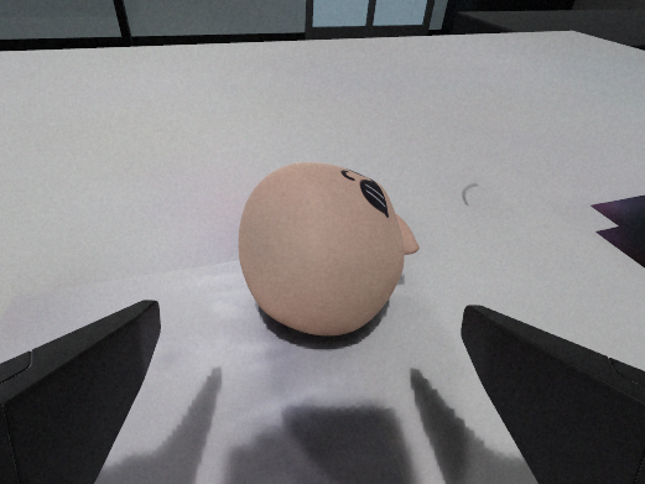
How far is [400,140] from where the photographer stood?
1.233ft

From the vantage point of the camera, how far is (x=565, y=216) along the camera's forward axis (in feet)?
0.97

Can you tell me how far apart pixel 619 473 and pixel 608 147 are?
42.0 centimetres

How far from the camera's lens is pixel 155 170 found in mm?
306

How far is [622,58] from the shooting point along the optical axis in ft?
2.17

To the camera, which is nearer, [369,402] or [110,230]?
[369,402]

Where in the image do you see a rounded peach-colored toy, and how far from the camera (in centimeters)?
(305,264), 15.0 centimeters

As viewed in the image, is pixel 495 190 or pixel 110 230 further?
pixel 495 190

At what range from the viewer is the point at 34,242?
233 millimetres

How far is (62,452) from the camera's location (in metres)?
0.07

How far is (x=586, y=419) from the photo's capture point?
74 millimetres

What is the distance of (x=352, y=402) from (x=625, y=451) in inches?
4.72

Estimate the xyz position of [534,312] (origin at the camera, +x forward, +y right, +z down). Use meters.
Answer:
(0.223, 0.117, 0.038)

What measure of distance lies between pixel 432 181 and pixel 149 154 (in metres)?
0.25

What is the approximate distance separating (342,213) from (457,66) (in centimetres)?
53.7

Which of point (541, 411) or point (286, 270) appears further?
point (286, 270)

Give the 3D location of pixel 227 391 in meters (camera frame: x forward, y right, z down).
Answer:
(0.173, -0.044, 0.067)

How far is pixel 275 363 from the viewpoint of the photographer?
0.609ft
